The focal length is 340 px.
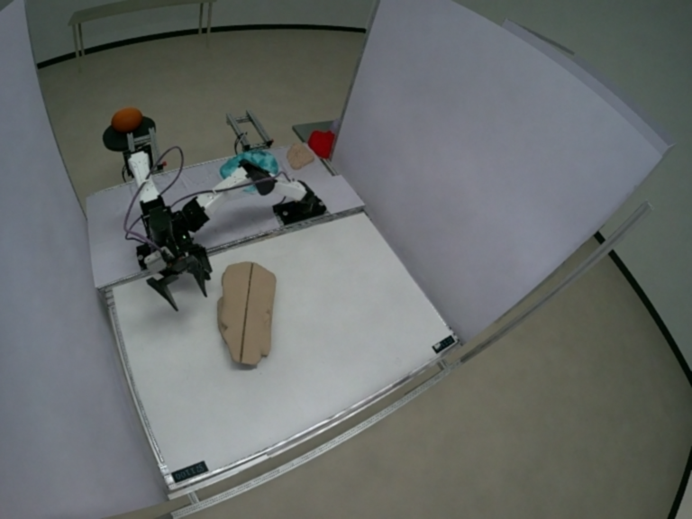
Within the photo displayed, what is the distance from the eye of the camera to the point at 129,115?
1510mm

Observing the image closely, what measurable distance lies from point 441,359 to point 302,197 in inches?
32.42

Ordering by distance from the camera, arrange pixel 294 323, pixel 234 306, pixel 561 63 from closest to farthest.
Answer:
pixel 234 306, pixel 294 323, pixel 561 63

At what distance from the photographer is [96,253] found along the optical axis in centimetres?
107.4

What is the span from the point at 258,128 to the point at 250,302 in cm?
106.8

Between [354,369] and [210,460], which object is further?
[354,369]

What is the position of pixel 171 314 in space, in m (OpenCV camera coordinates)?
(-0.591, 0.188, 1.041)

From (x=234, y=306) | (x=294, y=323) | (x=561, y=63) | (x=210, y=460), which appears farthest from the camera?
(x=561, y=63)

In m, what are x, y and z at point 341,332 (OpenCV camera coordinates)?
(-0.017, 0.254, 1.173)

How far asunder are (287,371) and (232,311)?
260mm

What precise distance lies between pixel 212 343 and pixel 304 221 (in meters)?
0.646

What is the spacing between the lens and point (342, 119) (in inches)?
59.50

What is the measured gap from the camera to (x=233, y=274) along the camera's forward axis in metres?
1.115

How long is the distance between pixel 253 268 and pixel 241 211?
0.355m

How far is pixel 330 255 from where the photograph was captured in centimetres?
135.7

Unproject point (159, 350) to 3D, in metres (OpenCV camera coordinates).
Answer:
(-0.603, 0.295, 0.958)

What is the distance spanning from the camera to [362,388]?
1068mm

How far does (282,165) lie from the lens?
5.237 feet

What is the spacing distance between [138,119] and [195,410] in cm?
158.5

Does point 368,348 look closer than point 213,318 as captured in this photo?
No

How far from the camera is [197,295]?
3.637 feet

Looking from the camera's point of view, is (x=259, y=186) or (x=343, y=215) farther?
(x=343, y=215)

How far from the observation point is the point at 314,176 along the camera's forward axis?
1.604 meters
